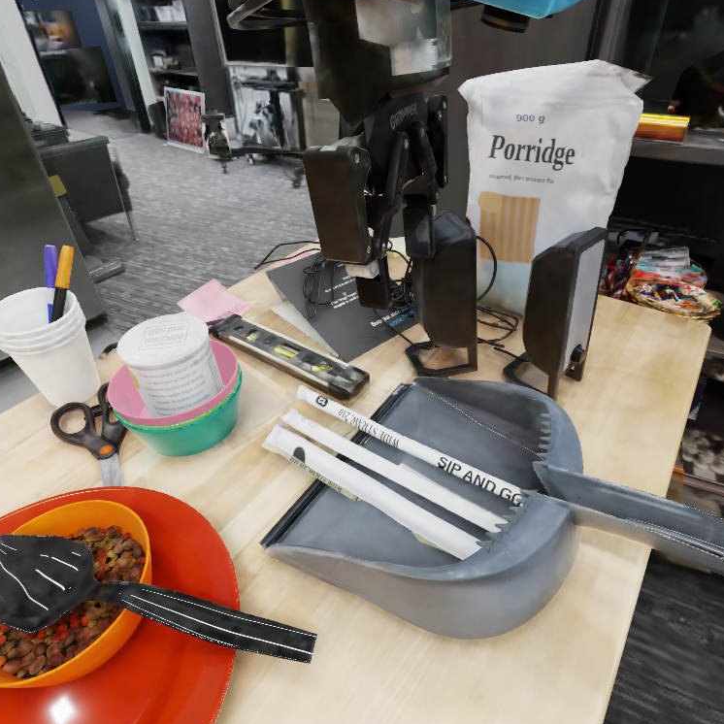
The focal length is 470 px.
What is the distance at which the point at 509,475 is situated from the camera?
16.59 inches

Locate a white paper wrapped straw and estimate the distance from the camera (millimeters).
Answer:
(307, 454), 419 millimeters

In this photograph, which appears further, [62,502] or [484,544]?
[62,502]

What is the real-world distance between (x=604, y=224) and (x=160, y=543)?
0.541 meters

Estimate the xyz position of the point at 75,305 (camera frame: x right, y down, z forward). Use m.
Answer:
(-0.286, -0.056, 0.473)

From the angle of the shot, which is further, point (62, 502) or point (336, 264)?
point (336, 264)

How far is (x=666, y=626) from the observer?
1.263m

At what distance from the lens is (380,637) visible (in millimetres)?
324

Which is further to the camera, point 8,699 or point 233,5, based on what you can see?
point 8,699

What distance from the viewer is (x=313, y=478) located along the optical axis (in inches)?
16.90

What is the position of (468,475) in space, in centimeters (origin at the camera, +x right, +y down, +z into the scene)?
(9.1, 9.7, 40.6)

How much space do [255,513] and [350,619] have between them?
120mm

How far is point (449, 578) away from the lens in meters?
0.283

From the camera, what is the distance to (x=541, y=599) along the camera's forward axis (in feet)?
1.023

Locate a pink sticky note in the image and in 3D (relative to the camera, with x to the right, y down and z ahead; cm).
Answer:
(210, 307), at (-20.7, -7.4, 64.5)

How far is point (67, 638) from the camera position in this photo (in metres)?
0.300

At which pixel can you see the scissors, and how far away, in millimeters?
[112, 438], 467 millimeters

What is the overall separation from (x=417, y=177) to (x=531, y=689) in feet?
1.100

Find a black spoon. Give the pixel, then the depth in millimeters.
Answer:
(31, 581), 314 millimeters

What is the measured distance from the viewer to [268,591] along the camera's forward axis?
1.151 feet

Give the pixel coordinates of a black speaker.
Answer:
(550, 285)

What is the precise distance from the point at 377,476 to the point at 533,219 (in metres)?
0.350
